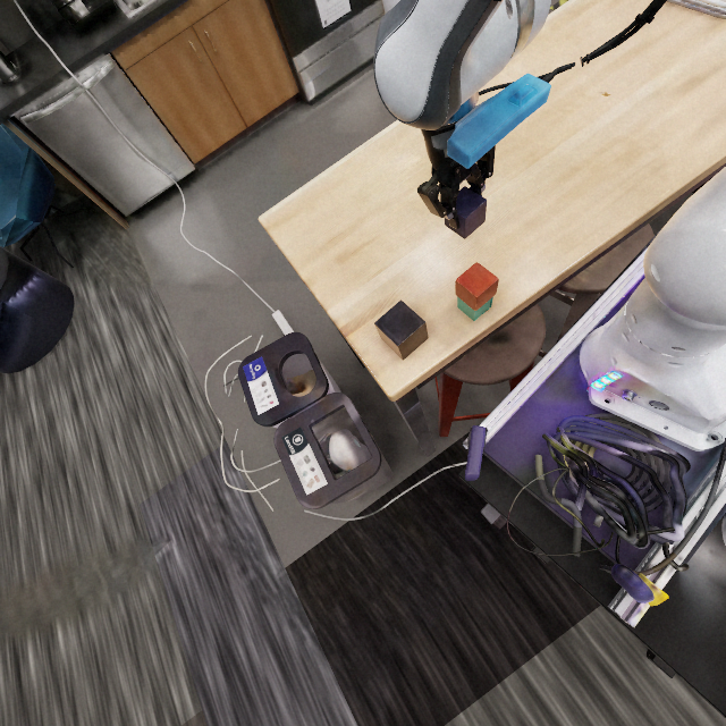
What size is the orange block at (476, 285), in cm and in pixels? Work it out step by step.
True size ~ 6.5 cm
Opposite edges: (462, 300), (490, 272)
Size in pixels = sqrt((490 - 462)**2 + (300 - 272)**2) = 40 px
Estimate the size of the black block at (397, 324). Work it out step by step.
True size ~ 9.3 cm
Opposite edges: (385, 312), (419, 346)
Size in pixels = sqrt((419 - 385)**2 + (346 - 312)**2) = 48 px
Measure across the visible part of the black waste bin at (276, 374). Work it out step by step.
True size ~ 29.6 cm
Opposite edges: (246, 400), (319, 360)
Size in pixels = sqrt((319 - 246)**2 + (400 - 360)**2) = 83 px
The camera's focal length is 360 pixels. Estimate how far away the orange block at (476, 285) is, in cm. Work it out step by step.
Depth = focal length * true size / size in pixels = 360 * 6.5 / 40 = 58.5 cm
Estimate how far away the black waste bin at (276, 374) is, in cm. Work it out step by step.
Depth = focal length * true size / size in pixels = 360 * 29.6 / 83 = 128.4 cm
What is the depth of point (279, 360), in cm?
130.9
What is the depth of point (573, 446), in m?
0.533
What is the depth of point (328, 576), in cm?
148.7
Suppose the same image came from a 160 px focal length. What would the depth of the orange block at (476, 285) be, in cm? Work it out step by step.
Depth = focal length * true size / size in pixels = 160 * 6.5 / 40 = 26.0 cm
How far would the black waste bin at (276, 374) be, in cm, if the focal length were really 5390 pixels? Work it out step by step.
Depth = focal length * true size / size in pixels = 5390 * 29.6 / 83 = 1922.2 cm
